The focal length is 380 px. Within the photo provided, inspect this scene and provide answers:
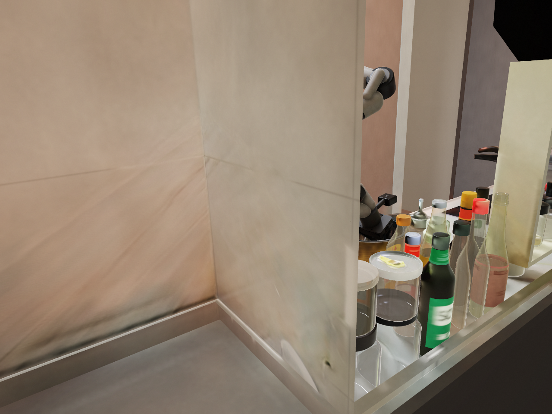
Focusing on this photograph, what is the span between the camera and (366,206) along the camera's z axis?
3.413 ft

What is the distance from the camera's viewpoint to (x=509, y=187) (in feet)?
2.743

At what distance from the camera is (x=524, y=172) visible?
0.804 m

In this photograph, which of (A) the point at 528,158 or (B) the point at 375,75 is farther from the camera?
(B) the point at 375,75

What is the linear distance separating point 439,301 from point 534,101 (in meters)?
0.447

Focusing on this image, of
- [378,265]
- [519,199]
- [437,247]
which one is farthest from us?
[519,199]

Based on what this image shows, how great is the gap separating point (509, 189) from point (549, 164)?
0.608 m

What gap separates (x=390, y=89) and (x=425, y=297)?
2.363ft

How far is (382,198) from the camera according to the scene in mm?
1105

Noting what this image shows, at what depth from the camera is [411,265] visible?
61.6 centimetres

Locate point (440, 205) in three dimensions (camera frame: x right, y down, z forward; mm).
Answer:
(337, -3, 775)

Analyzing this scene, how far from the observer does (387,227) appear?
1072 mm

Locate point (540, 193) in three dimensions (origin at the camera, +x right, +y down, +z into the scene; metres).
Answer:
(0.551, -0.028, 0.788)

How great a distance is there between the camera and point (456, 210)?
5.251ft

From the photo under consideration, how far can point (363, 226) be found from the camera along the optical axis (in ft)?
3.565

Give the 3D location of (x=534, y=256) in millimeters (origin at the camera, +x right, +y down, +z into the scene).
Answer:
(594, 114, 871)

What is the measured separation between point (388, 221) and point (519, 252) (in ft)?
1.040

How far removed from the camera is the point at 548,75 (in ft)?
2.403

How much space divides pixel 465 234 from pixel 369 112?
580mm

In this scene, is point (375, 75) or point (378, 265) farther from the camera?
point (375, 75)

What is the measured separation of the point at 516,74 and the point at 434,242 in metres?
0.398

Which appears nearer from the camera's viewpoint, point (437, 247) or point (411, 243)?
point (437, 247)

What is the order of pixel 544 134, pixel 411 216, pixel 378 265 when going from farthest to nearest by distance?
pixel 411 216, pixel 544 134, pixel 378 265
